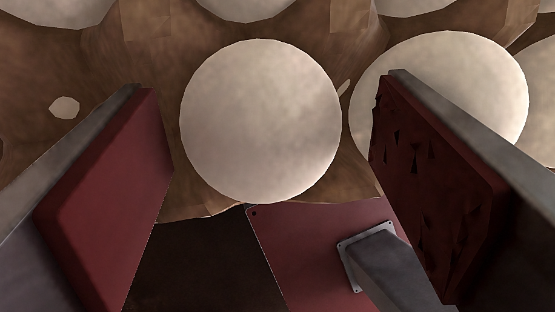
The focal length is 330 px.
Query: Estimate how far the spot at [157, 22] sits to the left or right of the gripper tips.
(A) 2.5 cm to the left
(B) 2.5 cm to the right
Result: (A) 2.5 cm to the left
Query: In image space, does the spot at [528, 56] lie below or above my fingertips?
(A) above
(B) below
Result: (A) above
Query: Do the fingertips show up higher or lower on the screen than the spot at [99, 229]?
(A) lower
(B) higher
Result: (B) higher
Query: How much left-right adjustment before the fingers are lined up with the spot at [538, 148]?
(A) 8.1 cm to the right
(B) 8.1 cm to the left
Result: (A) 8.1 cm to the right
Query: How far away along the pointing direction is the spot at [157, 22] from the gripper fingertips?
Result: 1.4 cm
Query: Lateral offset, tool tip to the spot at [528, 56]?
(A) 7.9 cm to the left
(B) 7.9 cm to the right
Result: (B) 7.9 cm to the right
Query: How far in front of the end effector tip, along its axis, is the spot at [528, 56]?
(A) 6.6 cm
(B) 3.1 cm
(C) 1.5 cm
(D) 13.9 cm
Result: (B) 3.1 cm
